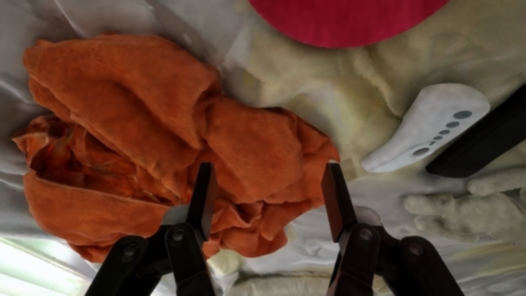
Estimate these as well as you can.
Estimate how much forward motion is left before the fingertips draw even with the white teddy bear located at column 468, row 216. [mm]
85mm
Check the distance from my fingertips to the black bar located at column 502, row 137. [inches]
11.0in
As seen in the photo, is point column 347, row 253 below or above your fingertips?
below
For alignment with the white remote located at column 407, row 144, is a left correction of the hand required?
nope
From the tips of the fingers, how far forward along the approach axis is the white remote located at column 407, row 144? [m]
0.072m
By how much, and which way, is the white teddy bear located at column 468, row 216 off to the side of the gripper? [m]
right: 0.300m
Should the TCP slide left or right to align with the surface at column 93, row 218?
left
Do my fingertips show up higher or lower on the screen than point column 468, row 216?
higher
